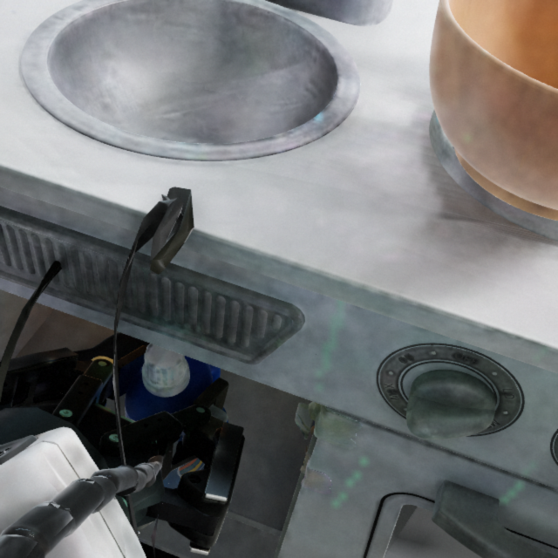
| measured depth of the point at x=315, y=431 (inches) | 12.4 |
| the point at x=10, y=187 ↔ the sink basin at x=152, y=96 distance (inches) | 5.6 |
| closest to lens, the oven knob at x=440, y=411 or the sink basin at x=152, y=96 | oven knob |
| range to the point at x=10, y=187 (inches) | 10.2 |
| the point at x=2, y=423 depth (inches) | 9.4 |
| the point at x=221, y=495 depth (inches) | 10.6 |
